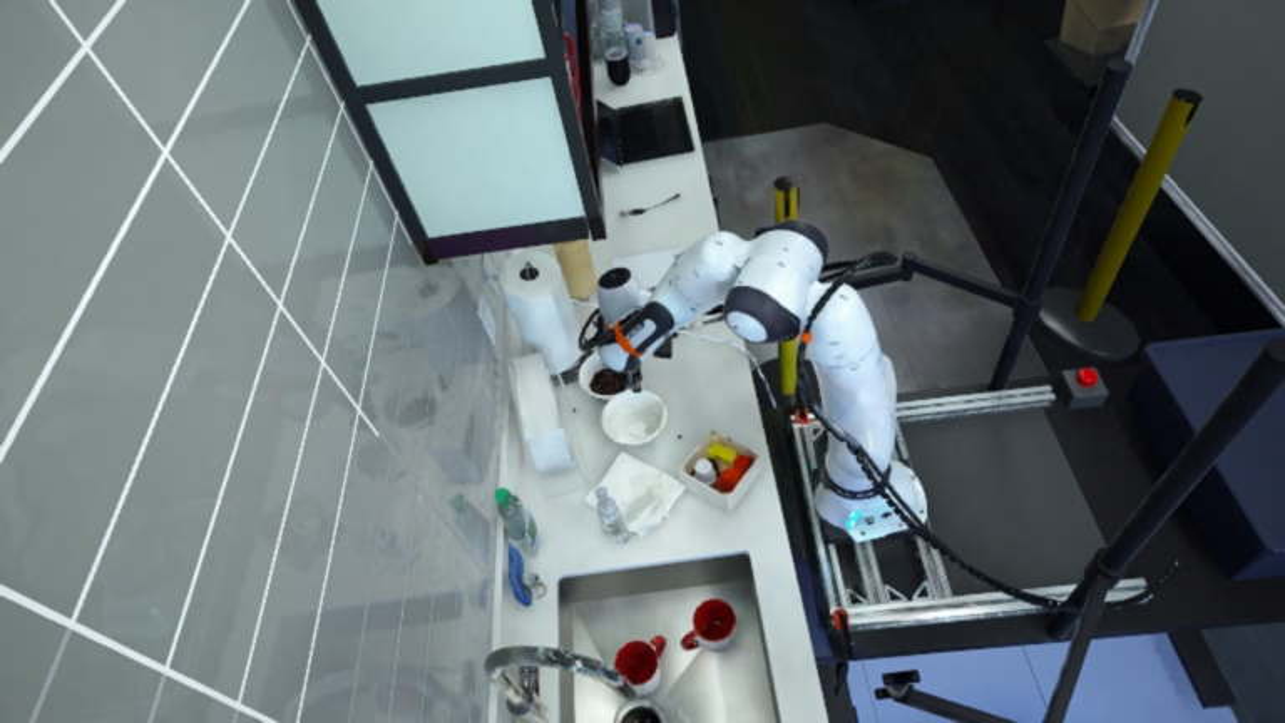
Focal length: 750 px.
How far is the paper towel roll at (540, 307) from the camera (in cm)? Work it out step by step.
Actual size ≈ 31.8 cm
Edges: (521, 252), (563, 371)
Size in pixels = √((563 - 521)² + (371 - 252)²) = 126 px
Distance from the camera = focal length × actual size / size in pixels = 750 × 31.8 / 126 = 189.3 cm
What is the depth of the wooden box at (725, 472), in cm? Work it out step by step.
Actual size ≈ 14.3 cm
Edges: (694, 450), (747, 488)
Size in pixels = √((747 - 694)² + (488 - 450)²) = 65 px
Distance from the camera = focal length × actual size / size in pixels = 750 × 14.3 / 65 = 165.0 cm
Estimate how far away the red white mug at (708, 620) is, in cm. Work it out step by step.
Actual size ≈ 10.6 cm
Edges: (707, 649), (710, 599)
Size in pixels = √((710 - 707)² + (649 - 599)²) = 50 px
Distance from the camera = focal length × actual size / size in pixels = 750 × 10.6 / 50 = 159.0 cm
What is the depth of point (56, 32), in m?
0.585
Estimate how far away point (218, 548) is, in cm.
68.2
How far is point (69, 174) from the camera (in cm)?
57.7
